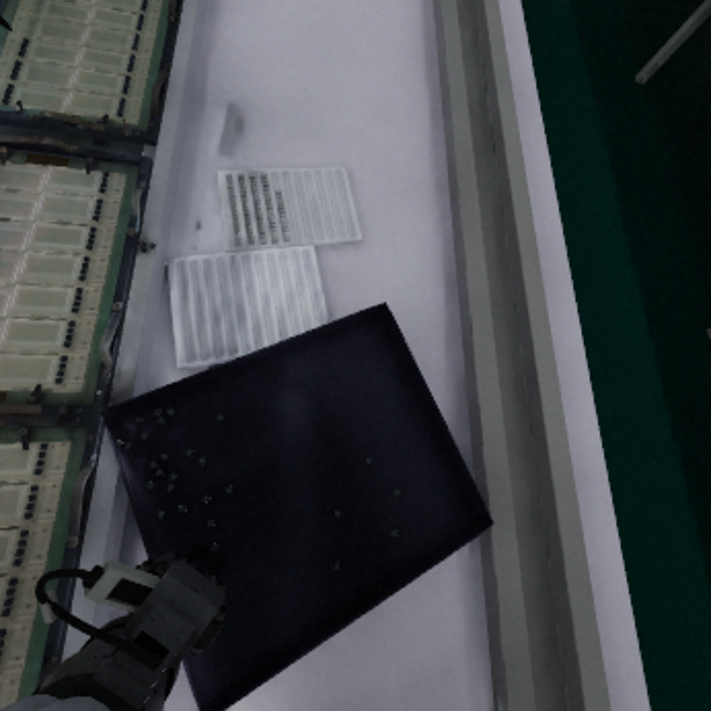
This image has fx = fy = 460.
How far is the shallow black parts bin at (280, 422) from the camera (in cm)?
53.8
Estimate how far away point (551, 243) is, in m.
0.908
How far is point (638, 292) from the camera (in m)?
1.836
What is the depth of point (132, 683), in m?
0.271
